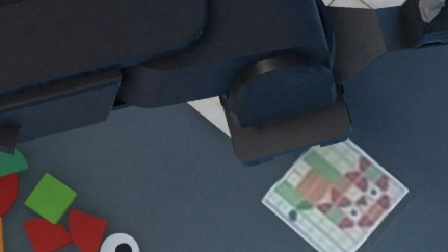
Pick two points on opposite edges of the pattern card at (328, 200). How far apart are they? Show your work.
True span ≈ 6.8 cm
Edge pixels: (299, 235), (369, 155)
Apparent span = √((369 - 299)² + (235 - 155)²) = 106 px
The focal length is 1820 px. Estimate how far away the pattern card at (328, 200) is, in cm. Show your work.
Depth = focal length · true span / apparent span = 1820 · 6.8 / 106 = 116.8 cm
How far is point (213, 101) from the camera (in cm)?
117.4
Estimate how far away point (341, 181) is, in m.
1.15
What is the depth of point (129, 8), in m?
0.88
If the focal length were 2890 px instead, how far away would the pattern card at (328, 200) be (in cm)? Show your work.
Depth = focal length · true span / apparent span = 2890 · 6.8 / 106 = 185.4 cm
